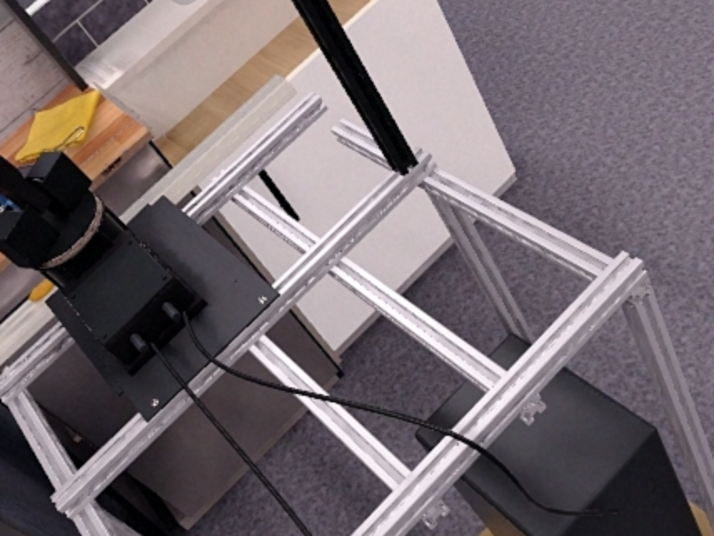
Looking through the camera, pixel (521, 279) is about 1.52 m away.
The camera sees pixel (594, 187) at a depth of 1.57 m.
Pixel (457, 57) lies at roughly 1.45 m from the camera.
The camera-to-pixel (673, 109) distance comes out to 1.61 m.
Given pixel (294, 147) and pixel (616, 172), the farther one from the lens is pixel (616, 172).
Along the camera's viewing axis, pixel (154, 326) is 0.85 m out.
